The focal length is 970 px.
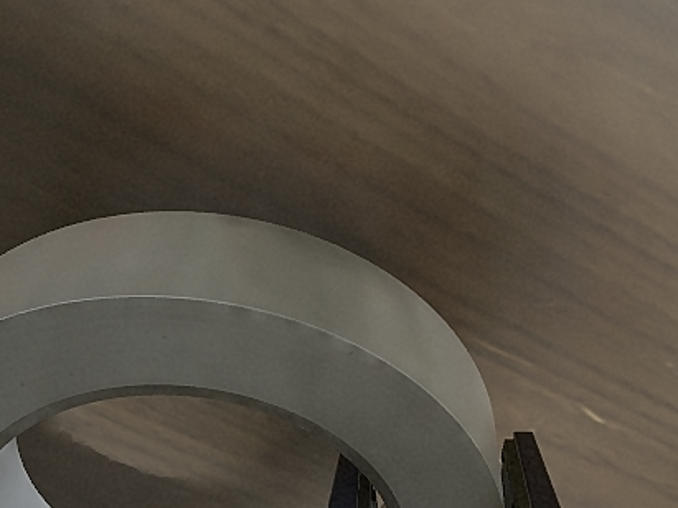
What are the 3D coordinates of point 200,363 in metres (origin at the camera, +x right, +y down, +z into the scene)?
(-0.022, 0.017, 0.156)

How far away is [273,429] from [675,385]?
3.78 inches

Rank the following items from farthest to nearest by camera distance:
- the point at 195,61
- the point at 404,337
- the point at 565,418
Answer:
the point at 565,418 > the point at 195,61 > the point at 404,337

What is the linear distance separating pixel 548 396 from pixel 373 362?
8.8 cm

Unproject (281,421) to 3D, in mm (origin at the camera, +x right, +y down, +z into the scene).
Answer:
(-14, 40, 237)

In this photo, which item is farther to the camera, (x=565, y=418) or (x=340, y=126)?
(x=565, y=418)

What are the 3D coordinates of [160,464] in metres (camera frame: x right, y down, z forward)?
(-0.044, 0.052, 0.247)

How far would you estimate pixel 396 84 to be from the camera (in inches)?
7.26

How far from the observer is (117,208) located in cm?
20.4

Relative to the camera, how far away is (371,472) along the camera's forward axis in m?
0.168

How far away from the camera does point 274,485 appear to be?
0.820 feet

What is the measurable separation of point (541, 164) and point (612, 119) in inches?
0.65

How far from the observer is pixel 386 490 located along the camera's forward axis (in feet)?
0.559

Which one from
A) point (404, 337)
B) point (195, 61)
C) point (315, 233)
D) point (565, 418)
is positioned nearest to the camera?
point (404, 337)

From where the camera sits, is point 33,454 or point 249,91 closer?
point 249,91

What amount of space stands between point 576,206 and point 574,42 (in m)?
0.037

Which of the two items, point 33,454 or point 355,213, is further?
point 33,454

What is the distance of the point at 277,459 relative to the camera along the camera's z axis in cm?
24.5

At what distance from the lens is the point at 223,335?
152mm

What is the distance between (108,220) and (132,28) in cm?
3.8

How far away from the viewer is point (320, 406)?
16.0 centimetres

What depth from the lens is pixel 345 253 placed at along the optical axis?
0.558 feet

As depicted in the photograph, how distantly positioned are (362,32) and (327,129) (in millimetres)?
22
